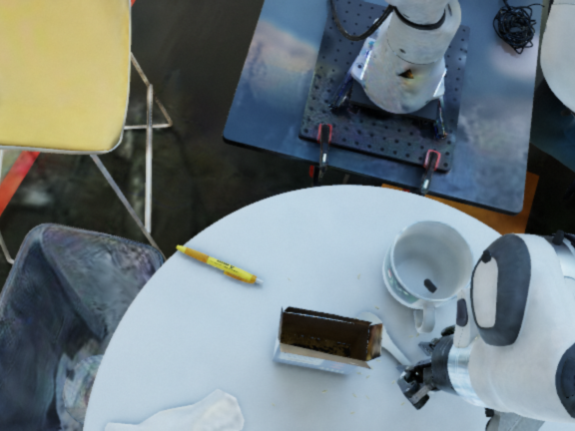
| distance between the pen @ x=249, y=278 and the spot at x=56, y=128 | 0.6 m |
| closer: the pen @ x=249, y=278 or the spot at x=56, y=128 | the pen @ x=249, y=278 |
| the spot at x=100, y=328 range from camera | 1.6 m |
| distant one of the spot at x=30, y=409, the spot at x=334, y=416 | the spot at x=30, y=409 |
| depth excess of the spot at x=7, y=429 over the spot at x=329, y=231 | 0.3 m |
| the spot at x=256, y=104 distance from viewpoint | 1.2 m |
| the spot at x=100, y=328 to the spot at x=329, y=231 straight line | 1.0 m |
